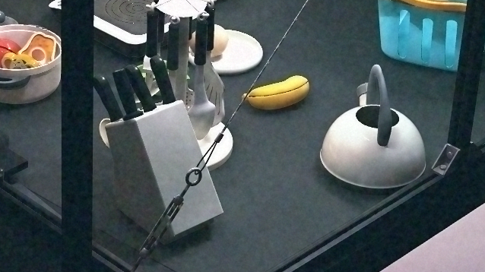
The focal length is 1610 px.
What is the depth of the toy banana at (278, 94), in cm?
211.1
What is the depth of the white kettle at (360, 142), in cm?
190.3
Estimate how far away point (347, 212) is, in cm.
185.0
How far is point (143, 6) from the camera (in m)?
2.19
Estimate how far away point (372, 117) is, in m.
1.97
